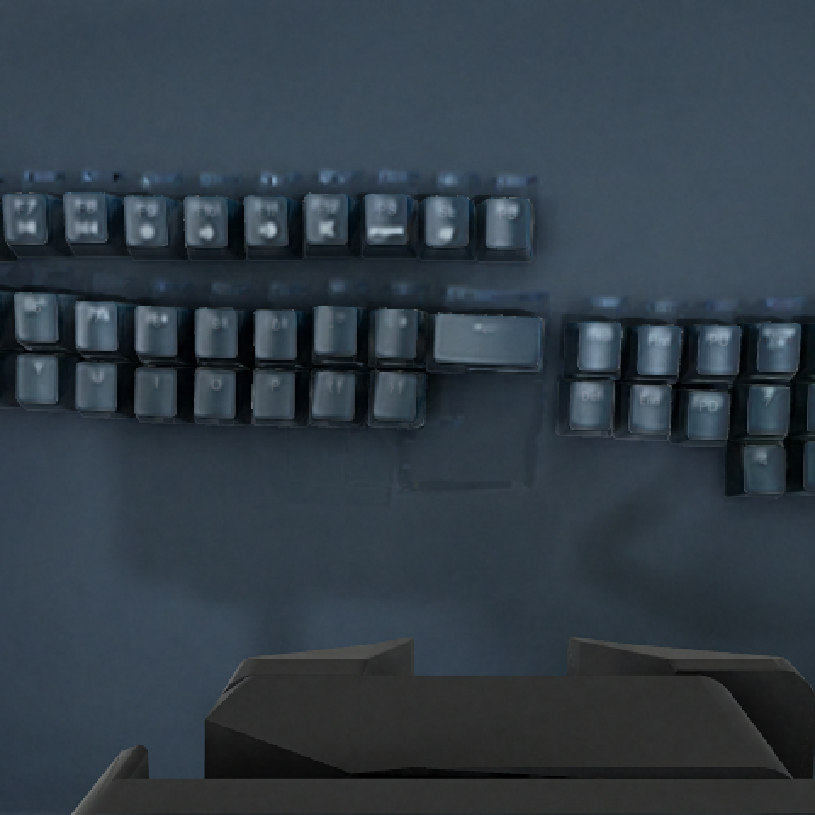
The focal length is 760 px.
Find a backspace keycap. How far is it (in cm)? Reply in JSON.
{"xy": [483, 337], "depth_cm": 22.8}
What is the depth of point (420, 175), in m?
0.236
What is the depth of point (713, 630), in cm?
24.4
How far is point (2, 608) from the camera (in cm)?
24.3
